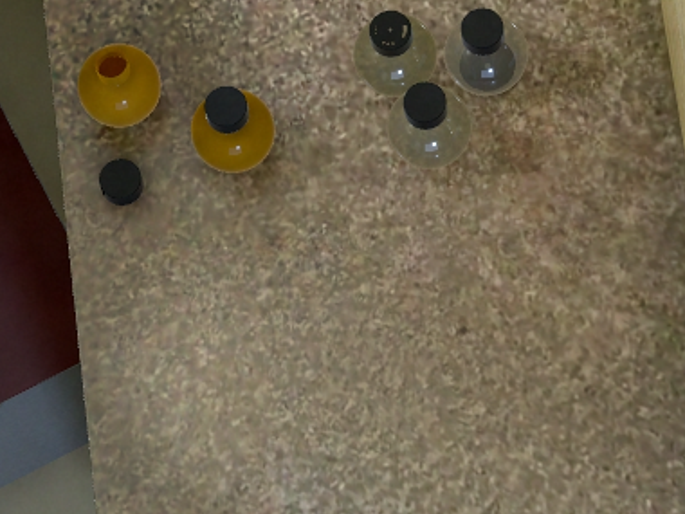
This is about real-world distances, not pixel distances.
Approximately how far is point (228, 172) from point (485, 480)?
394mm

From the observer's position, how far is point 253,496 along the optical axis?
4.403 metres

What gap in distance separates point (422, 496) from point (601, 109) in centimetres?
42.4

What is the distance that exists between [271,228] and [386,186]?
0.119m

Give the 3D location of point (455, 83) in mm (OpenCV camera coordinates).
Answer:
(110, -169, 4525)

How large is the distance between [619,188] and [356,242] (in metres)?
0.258

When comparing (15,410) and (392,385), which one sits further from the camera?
(15,410)

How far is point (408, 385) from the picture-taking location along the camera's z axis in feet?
14.525

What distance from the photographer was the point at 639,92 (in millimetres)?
4506

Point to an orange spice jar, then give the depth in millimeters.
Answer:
(127, 78), 4473 millimeters

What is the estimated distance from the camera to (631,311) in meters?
4.433

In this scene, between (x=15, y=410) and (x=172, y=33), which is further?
(x=15, y=410)

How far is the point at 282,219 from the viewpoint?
449.3 centimetres

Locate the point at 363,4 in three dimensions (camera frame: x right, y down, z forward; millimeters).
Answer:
(20, -248, 4561)

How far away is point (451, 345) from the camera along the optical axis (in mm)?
4437

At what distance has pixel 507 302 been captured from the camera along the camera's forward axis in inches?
175.05

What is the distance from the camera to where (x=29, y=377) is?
5059 millimetres
